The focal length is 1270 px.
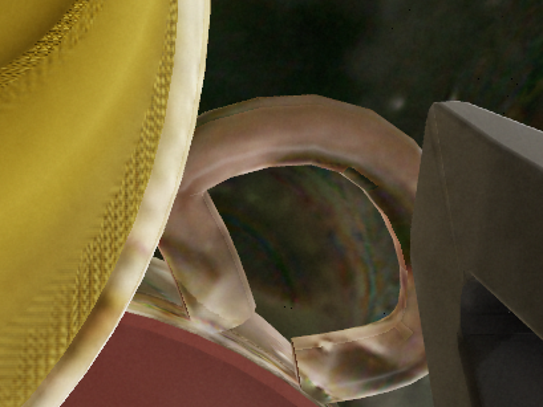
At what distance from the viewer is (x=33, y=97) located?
10.05 inches

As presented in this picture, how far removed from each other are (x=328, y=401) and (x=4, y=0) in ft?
0.392

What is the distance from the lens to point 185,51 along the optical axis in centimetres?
11.3

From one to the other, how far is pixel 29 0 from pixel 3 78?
0.022 metres

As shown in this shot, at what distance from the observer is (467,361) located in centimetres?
9.0

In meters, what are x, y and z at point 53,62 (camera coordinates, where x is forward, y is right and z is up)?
(0.265, -0.046, 0.030)

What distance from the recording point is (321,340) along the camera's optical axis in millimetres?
299

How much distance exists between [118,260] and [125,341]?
246mm

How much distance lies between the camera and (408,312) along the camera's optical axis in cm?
29.5

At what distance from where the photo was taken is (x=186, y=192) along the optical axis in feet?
0.915

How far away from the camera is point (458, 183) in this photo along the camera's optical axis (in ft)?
0.294

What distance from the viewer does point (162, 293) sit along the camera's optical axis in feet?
1.009

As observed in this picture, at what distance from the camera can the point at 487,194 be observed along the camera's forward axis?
3.26 inches

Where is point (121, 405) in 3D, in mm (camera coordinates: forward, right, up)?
(368, -43, -58)

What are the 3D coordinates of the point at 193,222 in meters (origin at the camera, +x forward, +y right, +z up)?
(0.281, -0.017, -0.004)
